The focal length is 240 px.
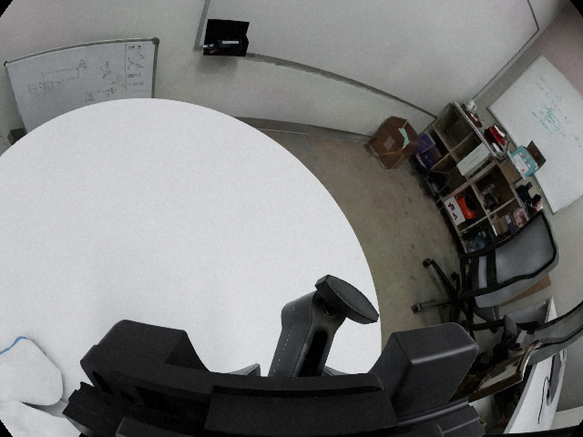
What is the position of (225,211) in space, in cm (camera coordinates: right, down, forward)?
(-11.3, -1.2, 40.8)

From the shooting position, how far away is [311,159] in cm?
165.1

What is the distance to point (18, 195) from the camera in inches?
9.34

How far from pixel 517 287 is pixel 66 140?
1820 millimetres

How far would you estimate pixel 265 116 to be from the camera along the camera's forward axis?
1517 mm

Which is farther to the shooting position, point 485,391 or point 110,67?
point 110,67

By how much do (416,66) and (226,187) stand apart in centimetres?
167.2

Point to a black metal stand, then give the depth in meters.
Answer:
[322,312], 0.129 meters

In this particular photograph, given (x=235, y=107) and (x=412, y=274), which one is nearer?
(x=235, y=107)

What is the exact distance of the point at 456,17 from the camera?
0.93m

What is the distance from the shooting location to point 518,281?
0.86 meters

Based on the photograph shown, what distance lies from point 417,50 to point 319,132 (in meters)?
0.97

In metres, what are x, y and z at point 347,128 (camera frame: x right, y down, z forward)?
(0.451, -0.722, 1.840)

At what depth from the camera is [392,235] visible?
1.63m

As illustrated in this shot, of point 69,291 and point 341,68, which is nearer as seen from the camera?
point 69,291

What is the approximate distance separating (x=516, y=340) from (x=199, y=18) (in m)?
2.51

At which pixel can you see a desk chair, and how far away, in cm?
[514,268], 95.8 cm

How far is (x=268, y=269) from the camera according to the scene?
0.39 m

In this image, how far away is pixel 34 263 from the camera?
0.721ft
